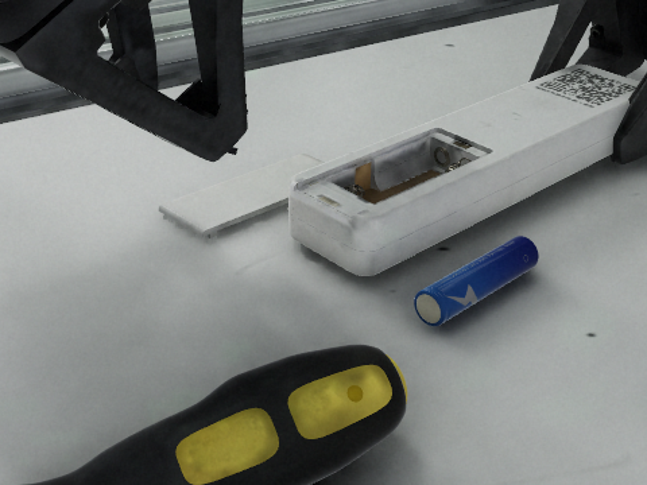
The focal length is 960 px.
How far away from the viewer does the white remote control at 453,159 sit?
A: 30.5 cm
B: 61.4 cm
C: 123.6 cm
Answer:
A
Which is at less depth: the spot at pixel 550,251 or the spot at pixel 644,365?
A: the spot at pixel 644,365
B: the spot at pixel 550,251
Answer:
A
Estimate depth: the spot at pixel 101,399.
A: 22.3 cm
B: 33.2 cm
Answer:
A
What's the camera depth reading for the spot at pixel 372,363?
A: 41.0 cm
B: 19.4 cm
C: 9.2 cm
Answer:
B
